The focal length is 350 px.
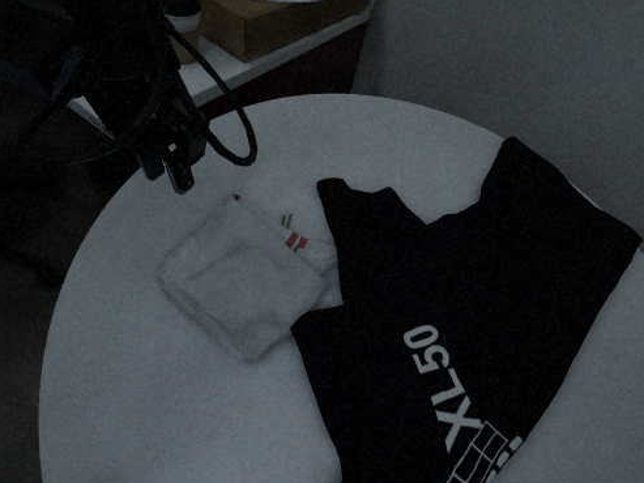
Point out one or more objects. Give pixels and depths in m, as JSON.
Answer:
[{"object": "white folded cloth", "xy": [233, 259], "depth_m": 0.443}, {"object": "black shirt", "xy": [429, 312], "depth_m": 0.448}]

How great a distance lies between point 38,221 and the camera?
1.229m

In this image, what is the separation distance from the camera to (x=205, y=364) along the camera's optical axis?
0.372 meters

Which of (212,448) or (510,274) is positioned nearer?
(212,448)

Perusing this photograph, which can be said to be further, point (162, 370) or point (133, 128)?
point (162, 370)

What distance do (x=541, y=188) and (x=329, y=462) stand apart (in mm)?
596

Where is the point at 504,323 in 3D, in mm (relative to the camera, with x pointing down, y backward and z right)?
(113, -461, 251)

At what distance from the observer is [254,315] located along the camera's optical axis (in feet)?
1.332

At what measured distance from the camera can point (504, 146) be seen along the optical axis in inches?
27.40

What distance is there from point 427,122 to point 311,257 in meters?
0.425

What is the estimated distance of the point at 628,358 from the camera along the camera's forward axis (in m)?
0.481

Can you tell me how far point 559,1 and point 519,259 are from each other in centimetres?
59.8

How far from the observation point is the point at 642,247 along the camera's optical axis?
91.4 cm

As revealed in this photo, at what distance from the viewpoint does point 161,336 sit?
1.249 feet

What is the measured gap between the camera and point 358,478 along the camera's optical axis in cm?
31.4

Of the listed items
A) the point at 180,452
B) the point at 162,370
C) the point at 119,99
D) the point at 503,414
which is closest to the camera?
the point at 119,99

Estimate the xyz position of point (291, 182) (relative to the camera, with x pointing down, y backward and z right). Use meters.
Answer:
(-0.091, -0.546, -0.045)

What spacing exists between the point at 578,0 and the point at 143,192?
90.9cm
